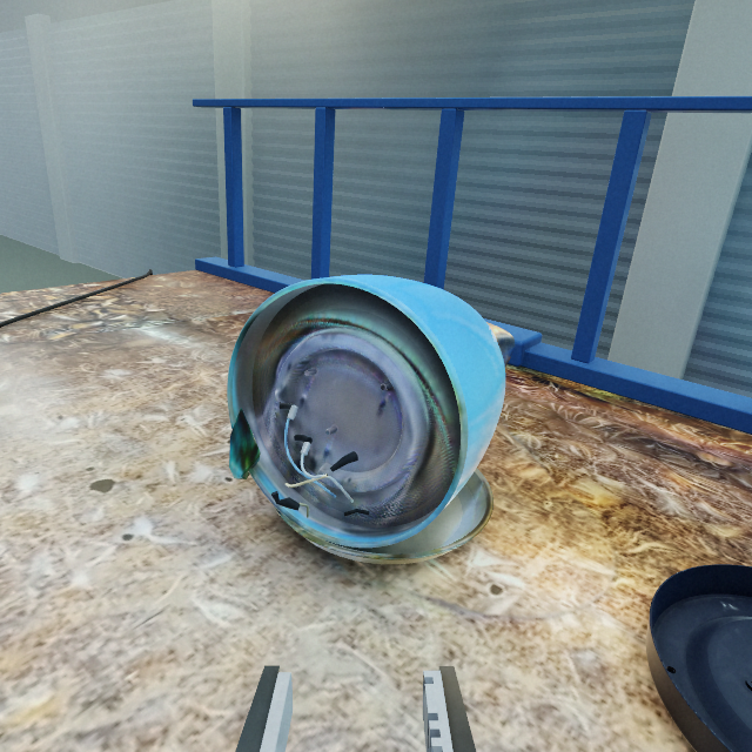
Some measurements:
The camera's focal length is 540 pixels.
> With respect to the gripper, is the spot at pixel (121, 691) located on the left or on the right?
left
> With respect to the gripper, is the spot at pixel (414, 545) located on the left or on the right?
right
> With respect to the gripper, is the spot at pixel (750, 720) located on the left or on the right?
right
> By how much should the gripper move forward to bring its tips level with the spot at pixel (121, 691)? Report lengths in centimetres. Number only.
9.5
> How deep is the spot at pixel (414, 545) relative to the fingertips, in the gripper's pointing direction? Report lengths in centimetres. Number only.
20.2
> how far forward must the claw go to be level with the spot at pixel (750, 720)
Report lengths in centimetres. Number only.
9.1
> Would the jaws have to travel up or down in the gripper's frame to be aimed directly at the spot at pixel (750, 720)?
down
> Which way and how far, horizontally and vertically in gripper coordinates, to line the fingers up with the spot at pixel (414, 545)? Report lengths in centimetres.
right 2.8 / down 7.8
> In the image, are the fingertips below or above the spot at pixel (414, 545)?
below
